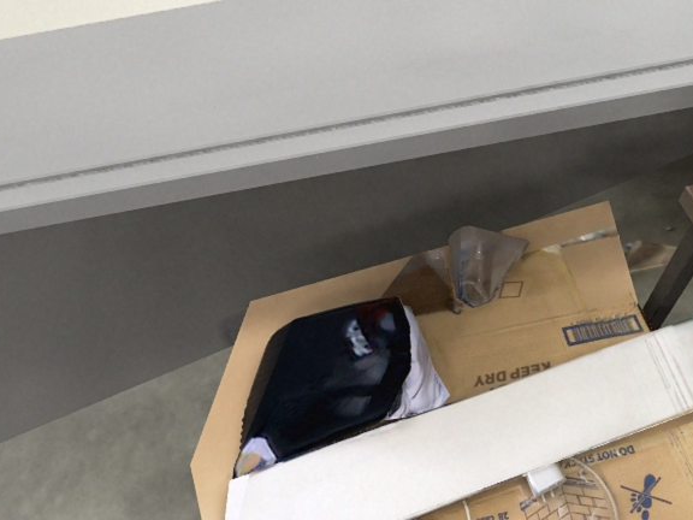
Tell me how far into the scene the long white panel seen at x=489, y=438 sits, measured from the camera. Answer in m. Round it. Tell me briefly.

Looks like 0.84 m.

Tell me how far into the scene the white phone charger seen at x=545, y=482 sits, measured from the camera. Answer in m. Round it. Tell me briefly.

Looks like 0.80 m.

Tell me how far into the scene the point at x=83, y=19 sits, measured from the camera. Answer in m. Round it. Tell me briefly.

Looks like 1.09 m.

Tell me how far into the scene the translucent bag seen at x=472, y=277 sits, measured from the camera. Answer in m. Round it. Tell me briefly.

Looks like 0.99 m.

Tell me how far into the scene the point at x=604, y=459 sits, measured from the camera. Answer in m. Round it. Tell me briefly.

Looks like 0.83 m.

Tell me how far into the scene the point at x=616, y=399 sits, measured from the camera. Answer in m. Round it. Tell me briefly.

Looks like 0.84 m.

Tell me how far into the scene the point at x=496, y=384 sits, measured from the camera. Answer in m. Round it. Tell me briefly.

Maybe 0.92 m.

